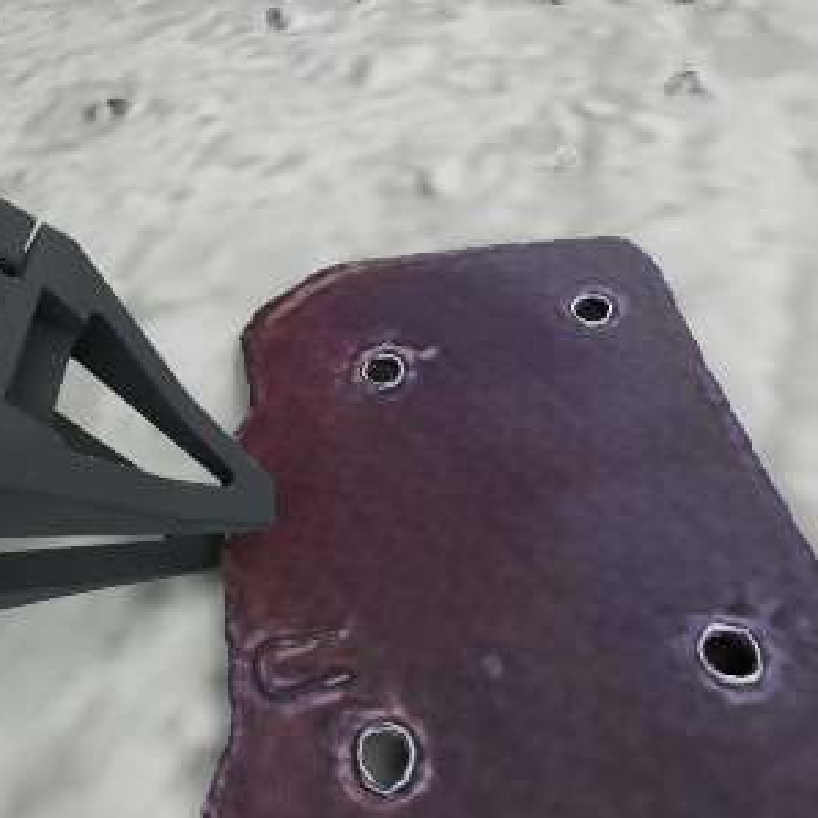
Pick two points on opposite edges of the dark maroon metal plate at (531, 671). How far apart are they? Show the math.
Real span ≈ 15.0 cm
Edge pixels: (225, 627), (803, 537)
Span in the image = √((803 − 225)² + (627 − 537)²) = 585 px
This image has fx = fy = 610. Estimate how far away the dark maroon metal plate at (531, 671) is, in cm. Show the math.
Distance = focal length × real span / span in the image = 610 × 15.0 / 585 = 15.6 cm
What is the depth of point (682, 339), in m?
0.197
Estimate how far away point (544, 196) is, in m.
0.259
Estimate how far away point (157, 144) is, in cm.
31.0
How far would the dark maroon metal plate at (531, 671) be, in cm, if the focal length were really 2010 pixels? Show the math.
Distance = focal length × real span / span in the image = 2010 × 15.0 / 585 = 51.5 cm
